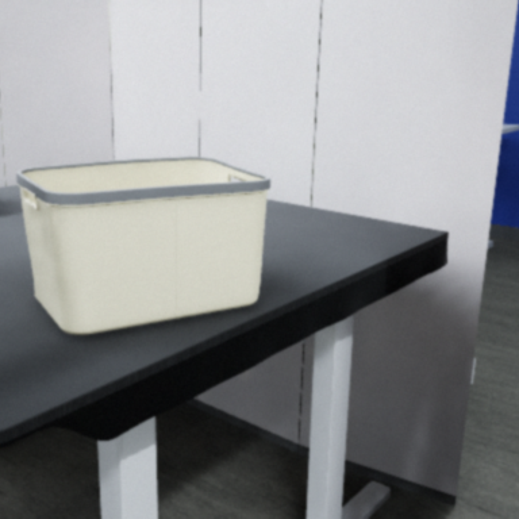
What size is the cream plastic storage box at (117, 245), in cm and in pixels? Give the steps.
Actual span ≈ 35.1 cm
Opposite edges: (29, 253), (263, 233)
Span in pixels = √((263 − 29)² + (253 − 233)²) = 235 px
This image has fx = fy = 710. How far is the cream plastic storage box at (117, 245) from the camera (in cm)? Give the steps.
Distance from the camera = focal length × actual span ÷ span in pixels = 710 × 35.1 ÷ 235 = 106.0 cm
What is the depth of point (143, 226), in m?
0.97
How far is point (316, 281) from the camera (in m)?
1.24
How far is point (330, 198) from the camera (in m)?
1.83
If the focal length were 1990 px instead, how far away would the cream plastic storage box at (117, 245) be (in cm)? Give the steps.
Distance from the camera = focal length × actual span ÷ span in pixels = 1990 × 35.1 ÷ 235 = 297.2 cm
